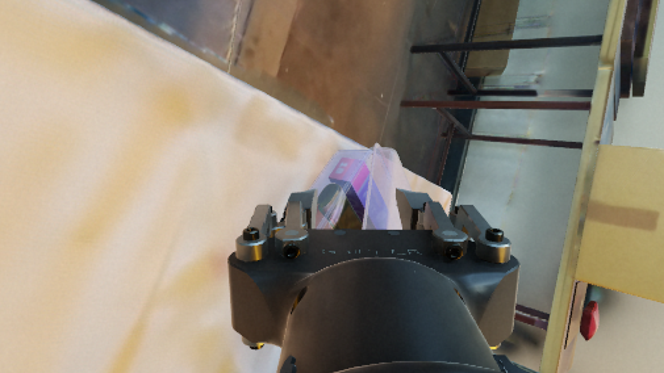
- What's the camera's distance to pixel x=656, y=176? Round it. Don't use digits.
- one hundred centimetres
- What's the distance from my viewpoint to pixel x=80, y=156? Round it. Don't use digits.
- sixteen centimetres
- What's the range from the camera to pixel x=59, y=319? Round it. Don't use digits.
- seventeen centimetres
